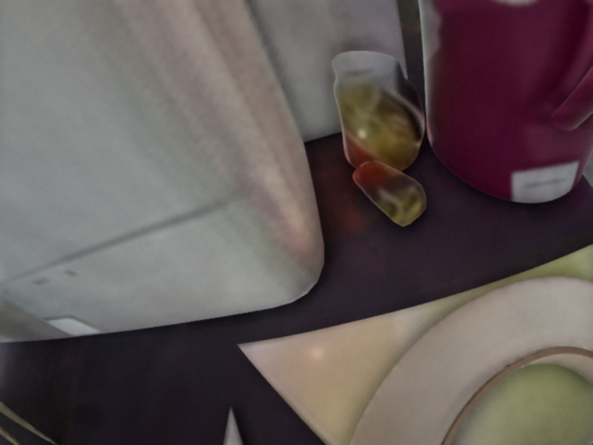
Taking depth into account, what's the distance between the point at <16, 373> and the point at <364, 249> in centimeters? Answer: Roughly 31.0 cm
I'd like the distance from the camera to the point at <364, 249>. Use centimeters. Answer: Roughly 14.2 cm
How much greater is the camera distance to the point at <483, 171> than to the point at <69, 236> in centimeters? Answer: Roughly 4.6 cm
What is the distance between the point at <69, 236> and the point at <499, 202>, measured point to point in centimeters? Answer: Roughly 18.7 cm
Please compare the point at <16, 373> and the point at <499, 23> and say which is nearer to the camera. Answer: The point at <499, 23>
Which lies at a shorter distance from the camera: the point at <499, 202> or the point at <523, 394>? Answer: The point at <523, 394>
